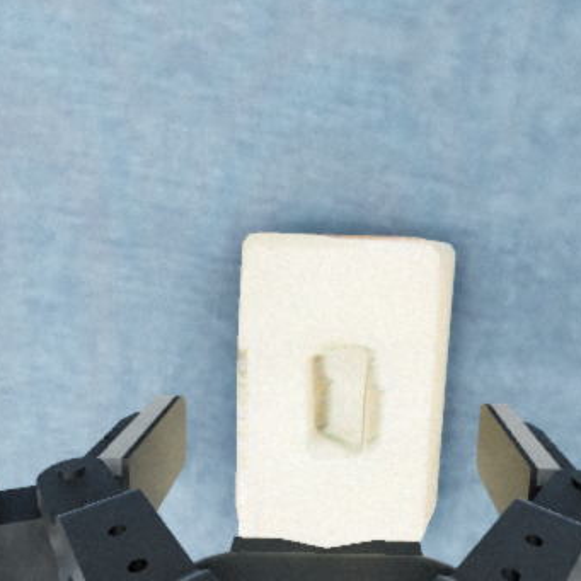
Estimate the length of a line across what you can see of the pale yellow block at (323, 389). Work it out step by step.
Actual size ~ 7.3 cm
Opposite edges: (237, 386), (444, 394)
Size in the image = sqrt((444 - 237)**2 + (394 - 386)**2) = 207 px
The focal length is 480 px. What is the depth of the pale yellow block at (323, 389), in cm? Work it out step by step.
Depth = focal length * actual size / size in the image = 480 * 7.3 / 207 = 16.9 cm
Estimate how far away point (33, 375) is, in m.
0.191
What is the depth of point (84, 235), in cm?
18.2
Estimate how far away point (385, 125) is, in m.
0.176
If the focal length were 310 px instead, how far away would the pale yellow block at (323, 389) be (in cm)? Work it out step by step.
Depth = focal length * actual size / size in the image = 310 * 7.3 / 207 = 10.9 cm
